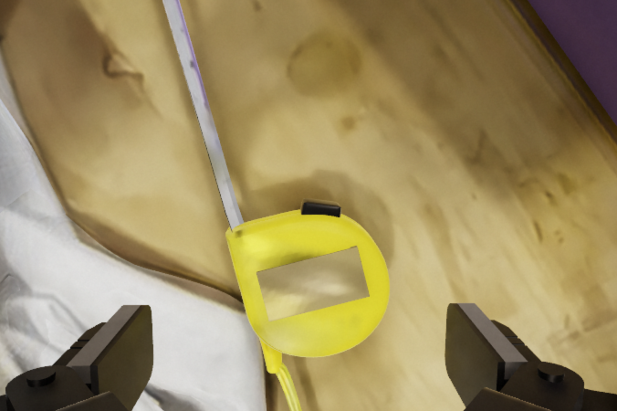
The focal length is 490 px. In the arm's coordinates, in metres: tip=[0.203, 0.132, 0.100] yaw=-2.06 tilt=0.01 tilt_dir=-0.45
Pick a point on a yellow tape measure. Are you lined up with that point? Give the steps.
Yellow tape measure: pixel (296, 291)
Where the gripper would land: (300, 282)
Error right in the picture ≈ -0.002 m
Error up in the picture ≈ -0.003 m
Picture right, in the arm's axes = (cos(yaw), sin(yaw)) = (cos(-2.06), sin(-2.06)) = (-0.470, -0.883)
Picture up, in the arm's axes = (-sin(yaw), cos(yaw)) = (0.883, -0.470)
Move = error right × picture right + error up × picture up = -0.002 × (-0.470, -0.883) + (-0.003) × (0.883, -0.470) = (-0.002, 0.003) m
New position = tip + move = (0.203, 0.132) + (-0.002, 0.003) = (0.201, 0.135) m
Distance to move = √((-0.002)² + 0.003²) = 0.004 m
Lined up (within 0.02 m)? 0.004 < 0.02, so yes
